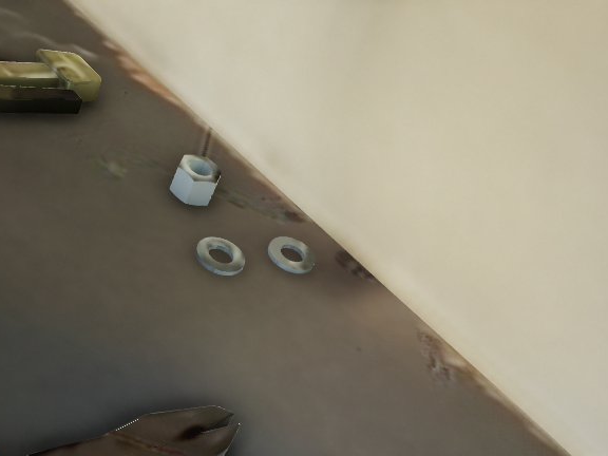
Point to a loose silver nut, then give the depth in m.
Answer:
[201,186], 0.516 m

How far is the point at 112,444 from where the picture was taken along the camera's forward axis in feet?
1.253

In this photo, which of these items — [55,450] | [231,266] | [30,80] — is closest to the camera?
[55,450]

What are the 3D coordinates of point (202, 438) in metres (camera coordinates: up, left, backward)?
(-0.076, 0.037, -0.400)

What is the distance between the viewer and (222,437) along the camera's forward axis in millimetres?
404

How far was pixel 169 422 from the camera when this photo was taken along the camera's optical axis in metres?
0.399

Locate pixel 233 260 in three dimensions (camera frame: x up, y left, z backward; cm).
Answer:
(-1.4, 3.2, -50.0)

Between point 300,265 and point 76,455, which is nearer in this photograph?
point 76,455

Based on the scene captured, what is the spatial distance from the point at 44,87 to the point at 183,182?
0.289 feet

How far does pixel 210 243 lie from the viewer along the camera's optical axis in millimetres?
503

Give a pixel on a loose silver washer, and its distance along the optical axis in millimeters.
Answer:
(306, 253), 525 millimeters

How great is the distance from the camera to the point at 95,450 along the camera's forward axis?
1.238 ft

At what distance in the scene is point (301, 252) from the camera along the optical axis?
525 mm

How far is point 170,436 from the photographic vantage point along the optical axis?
1.295 feet

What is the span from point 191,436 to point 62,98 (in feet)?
0.676

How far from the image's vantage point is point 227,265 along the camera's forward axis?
0.496 m

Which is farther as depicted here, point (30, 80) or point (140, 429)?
point (30, 80)

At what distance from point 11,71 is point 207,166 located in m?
0.105
